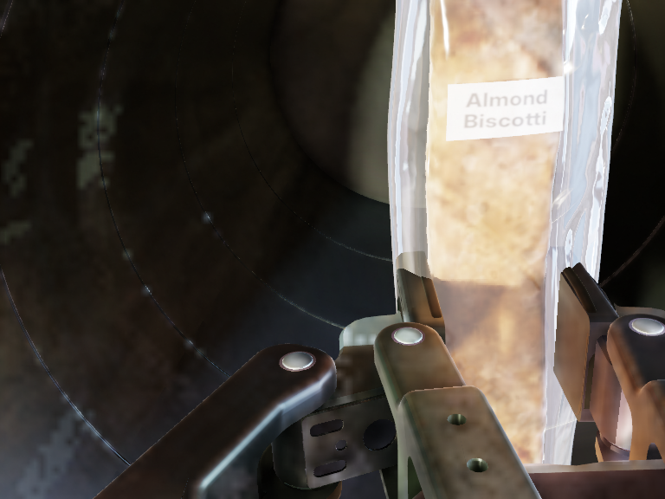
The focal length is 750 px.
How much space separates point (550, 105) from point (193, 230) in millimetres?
202

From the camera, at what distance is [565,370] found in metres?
0.148

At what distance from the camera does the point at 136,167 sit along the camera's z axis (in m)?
0.276

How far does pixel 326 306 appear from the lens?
0.344 meters

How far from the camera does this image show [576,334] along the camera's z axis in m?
0.141

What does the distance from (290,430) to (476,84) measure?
0.220 ft

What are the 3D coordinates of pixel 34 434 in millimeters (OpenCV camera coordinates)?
(-85, 53, 214)

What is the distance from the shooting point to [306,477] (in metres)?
0.120

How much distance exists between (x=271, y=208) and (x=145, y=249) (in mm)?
96

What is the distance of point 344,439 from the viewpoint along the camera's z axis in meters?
0.120

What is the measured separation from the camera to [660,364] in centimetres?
11.4

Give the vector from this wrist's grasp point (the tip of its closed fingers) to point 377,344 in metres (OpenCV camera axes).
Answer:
(-0.026, 0.007, -0.047)

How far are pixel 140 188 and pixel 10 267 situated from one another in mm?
75

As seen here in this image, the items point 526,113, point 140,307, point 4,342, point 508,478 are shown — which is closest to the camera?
point 508,478

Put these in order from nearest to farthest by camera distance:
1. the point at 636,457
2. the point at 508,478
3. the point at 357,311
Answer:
1. the point at 508,478
2. the point at 636,457
3. the point at 357,311

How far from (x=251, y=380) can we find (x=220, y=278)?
202mm

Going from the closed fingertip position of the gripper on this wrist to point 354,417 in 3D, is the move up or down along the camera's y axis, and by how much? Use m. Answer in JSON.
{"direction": "down", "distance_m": 0.019}

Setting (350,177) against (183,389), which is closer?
(183,389)

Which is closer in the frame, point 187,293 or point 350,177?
point 187,293

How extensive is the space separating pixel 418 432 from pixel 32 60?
0.155 metres

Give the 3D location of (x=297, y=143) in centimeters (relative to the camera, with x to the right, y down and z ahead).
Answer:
(-1.9, -5.8, 40.7)

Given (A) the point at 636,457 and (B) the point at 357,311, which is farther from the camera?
(B) the point at 357,311

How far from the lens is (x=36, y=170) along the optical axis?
21.8 centimetres

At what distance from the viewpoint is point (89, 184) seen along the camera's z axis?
0.248 meters

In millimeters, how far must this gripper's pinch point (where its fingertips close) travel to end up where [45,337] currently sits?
134

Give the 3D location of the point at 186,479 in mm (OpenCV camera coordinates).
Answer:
(-18, 29, 93)

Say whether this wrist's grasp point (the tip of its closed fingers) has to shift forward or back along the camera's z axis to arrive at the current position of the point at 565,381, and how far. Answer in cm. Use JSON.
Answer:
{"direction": "back", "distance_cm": 2.2}
